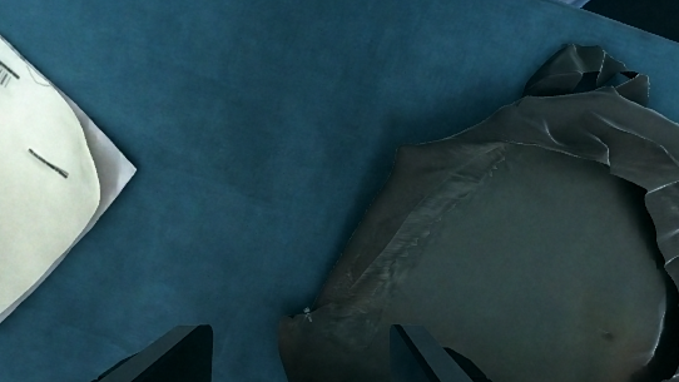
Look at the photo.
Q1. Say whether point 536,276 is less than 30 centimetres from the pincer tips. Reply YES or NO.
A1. YES.

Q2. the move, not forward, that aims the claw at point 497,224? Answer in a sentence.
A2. Adjust 12.9 centimetres right and 3.0 centimetres up.

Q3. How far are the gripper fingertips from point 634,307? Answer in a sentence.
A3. That's about 29.1 centimetres.

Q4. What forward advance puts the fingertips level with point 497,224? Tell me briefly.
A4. 12.6 centimetres along the approach axis.

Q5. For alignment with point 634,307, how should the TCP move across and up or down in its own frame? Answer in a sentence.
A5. The gripper should go 24.7 centimetres right and 3.5 centimetres down.

